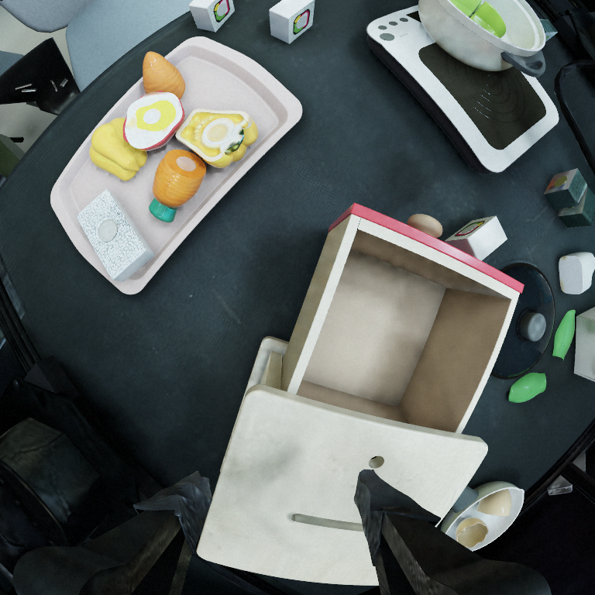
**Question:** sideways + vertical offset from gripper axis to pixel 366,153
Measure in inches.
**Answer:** Aligning the claw with pixel 366,153 in gripper coordinates takes 2.5 in right and 6.9 in up.

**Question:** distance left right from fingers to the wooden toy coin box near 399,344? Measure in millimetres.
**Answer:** Estimate: 86 mm right.

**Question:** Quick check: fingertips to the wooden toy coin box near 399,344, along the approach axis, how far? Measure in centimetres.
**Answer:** The wooden toy coin box near 399,344 is 13.2 cm ahead.

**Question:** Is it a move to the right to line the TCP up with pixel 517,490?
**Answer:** yes

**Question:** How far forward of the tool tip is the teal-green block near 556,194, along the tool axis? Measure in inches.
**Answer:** I'd say 5.2 in.

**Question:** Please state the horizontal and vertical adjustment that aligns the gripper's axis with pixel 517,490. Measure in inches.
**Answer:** The sideways and vertical offset from the gripper's axis to pixel 517,490 is 10.4 in right and 6.7 in down.

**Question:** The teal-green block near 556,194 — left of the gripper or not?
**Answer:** no

